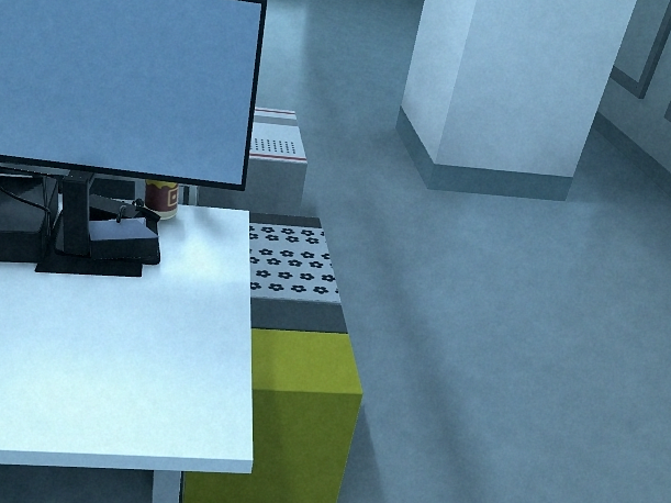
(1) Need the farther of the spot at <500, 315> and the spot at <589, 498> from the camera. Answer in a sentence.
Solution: The spot at <500, 315> lies farther out.
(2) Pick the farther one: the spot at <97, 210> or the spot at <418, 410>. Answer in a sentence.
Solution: The farther one is the spot at <418, 410>.
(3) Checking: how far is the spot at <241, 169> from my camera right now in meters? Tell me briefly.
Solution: Estimated at 1.24 meters.
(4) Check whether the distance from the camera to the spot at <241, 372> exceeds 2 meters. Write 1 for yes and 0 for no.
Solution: 0
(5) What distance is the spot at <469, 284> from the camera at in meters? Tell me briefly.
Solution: Approximately 2.89 meters.
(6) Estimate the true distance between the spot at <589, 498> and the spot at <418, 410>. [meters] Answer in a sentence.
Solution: The distance is about 0.51 meters.
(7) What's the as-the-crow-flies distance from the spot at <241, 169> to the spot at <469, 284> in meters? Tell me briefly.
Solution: Estimated: 1.80 meters.
